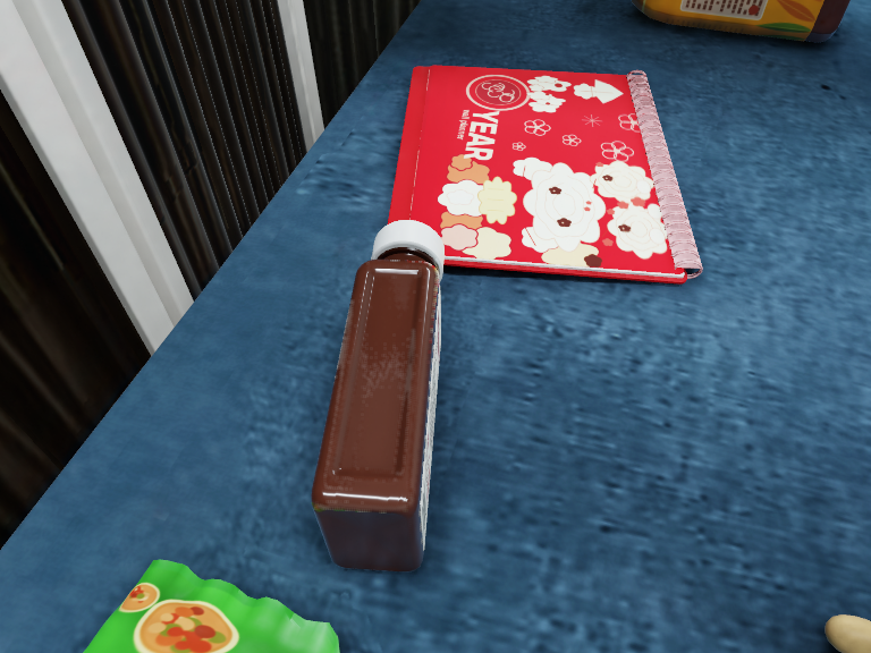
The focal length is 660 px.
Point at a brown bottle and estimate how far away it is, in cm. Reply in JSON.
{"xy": [370, 449], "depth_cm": 23.3}
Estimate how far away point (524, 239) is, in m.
0.374
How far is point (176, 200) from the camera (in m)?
0.513
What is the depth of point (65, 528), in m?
0.279
